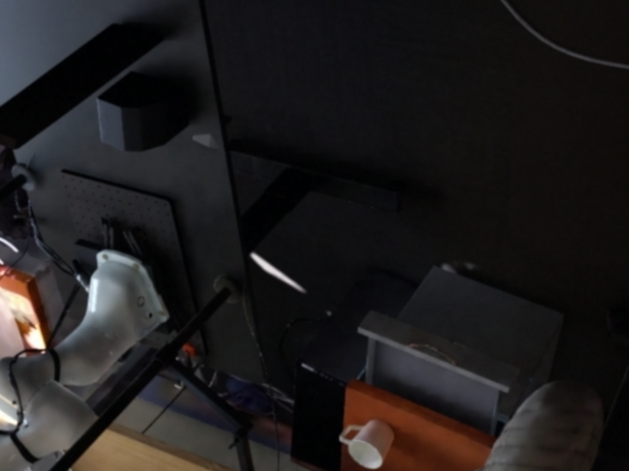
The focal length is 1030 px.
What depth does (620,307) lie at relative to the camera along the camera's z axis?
270.9cm

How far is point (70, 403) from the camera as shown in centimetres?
212.6

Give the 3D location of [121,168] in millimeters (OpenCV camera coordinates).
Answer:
(-407, -141, 2211)

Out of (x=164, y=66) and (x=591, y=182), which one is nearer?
(x=164, y=66)

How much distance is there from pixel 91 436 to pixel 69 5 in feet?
2.675

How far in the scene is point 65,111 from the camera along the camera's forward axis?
1717 millimetres

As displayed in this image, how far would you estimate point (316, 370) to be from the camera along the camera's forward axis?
277.8 centimetres

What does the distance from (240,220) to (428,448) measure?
811mm

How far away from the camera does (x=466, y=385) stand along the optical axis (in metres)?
2.472

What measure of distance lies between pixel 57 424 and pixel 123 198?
0.494 meters

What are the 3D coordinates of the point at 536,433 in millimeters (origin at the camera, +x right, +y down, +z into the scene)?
(443, 396, 2030)

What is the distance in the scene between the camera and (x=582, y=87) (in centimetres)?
240.2

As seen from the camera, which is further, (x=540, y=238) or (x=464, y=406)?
(x=540, y=238)

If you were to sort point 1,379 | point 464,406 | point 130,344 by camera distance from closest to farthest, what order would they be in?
point 1,379, point 130,344, point 464,406

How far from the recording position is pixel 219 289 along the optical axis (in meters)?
2.258

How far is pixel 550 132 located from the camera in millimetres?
2515

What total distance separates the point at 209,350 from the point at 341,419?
22.24 inches
